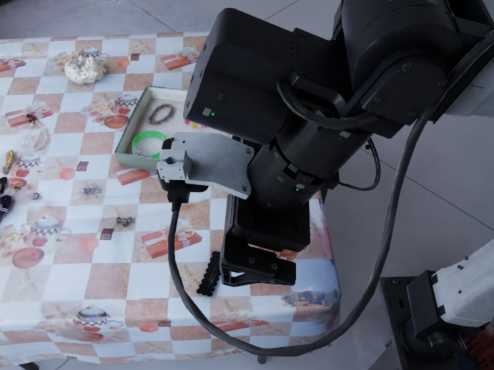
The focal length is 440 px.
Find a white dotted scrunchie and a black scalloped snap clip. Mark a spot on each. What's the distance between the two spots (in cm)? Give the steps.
White dotted scrunchie: pixel (82, 69), depth: about 101.2 cm
Black scalloped snap clip: pixel (201, 290), depth: about 70.7 cm
Gap in the image plane: about 54.1 cm
Depth gap = 101.2 - 70.7 = 30.5 cm
Straight-line distance = sqrt(gap in the image plane^2 + depth gap^2) = sqrt(54.1^2 + 30.5^2) = 62.1 cm
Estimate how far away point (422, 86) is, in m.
0.22
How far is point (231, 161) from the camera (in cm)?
35.8
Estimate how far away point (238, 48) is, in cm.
24.6
